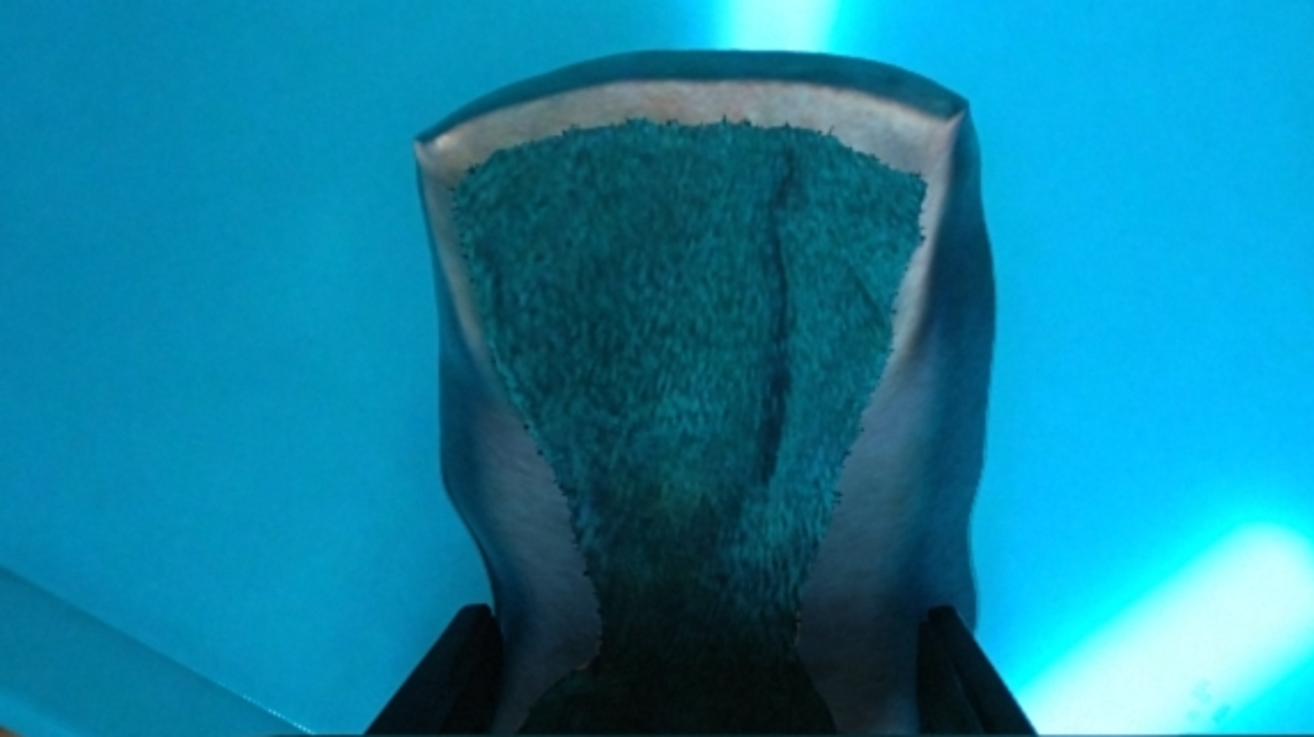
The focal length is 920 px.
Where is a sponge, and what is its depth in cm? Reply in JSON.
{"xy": [658, 386], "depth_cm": 9.5}
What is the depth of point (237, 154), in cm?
16.1
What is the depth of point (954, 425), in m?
0.114
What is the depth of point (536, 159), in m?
0.087
